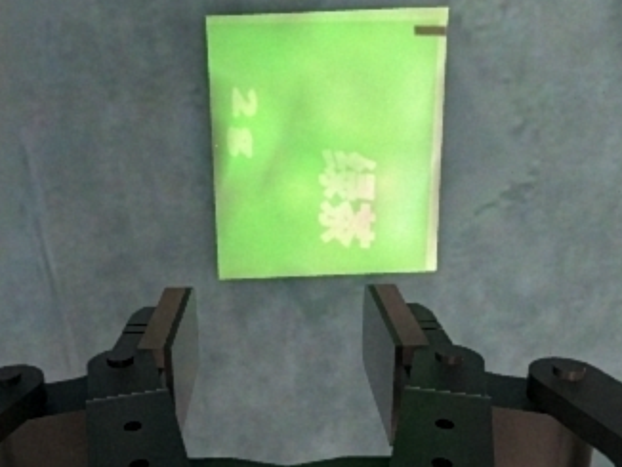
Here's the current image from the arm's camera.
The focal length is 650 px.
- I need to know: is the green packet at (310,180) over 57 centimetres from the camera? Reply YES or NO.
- NO
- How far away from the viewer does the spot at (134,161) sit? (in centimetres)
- roughly 24.8 centimetres
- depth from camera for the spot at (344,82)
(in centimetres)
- roughly 24.3 centimetres
